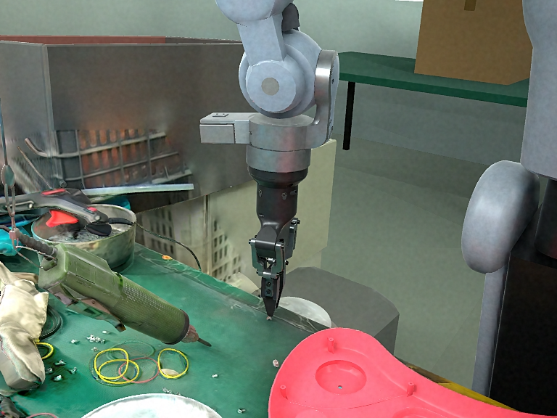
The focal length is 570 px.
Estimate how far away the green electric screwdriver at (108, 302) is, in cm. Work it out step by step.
Real size ~ 4.6 cm
Endpoints: (100, 319), (122, 275)
Size in pixels = sqrt((122 - 100)**2 + (319 - 275)**2) = 49 px
Distance = focal length * real size / size in pixels = 570 * 4.6 / 49 = 53.5 cm
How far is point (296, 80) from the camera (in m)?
0.572
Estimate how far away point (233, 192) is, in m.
1.281
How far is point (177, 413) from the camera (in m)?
0.517
